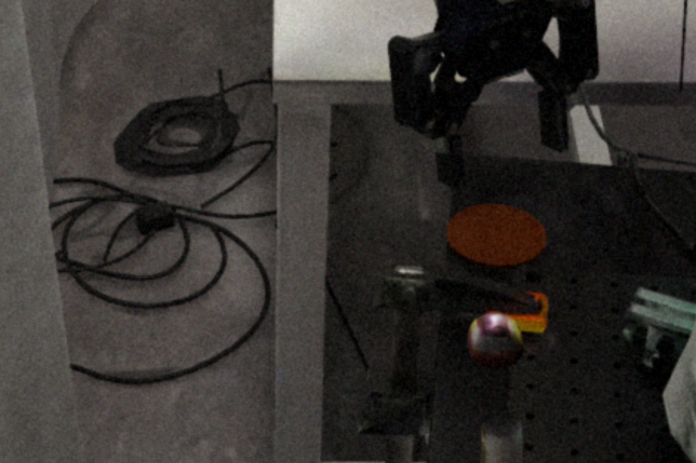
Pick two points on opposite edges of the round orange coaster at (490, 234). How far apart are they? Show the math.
Physical size ≈ 6.7 cm
Edges: (445, 236), (546, 236)
Size in pixels = 546 - 445 = 101 px
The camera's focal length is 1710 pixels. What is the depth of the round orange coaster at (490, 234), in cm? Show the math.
Depth = focal length * physical size / size in pixels = 1710 * 6.7 / 101 = 113.4 cm
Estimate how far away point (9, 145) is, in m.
1.297
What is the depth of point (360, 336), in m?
2.329
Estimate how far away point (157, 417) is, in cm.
219.5
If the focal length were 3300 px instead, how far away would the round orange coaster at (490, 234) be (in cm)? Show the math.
Depth = focal length * physical size / size in pixels = 3300 * 6.7 / 101 = 218.9 cm
